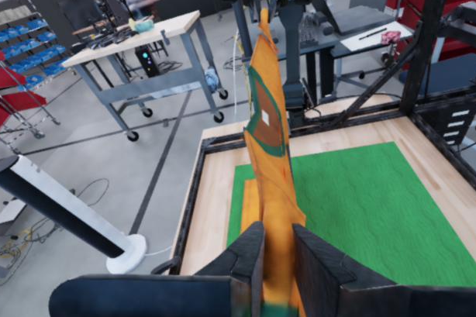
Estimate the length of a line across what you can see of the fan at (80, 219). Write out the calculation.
Physical size ≈ 93.8 cm
Edge pixels: (1, 159), (138, 263)
Apparent size = √((138 − 1)² + (263 − 159)²) = 172 px
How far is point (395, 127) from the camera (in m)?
0.745
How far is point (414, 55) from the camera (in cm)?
64.1
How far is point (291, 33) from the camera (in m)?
0.692
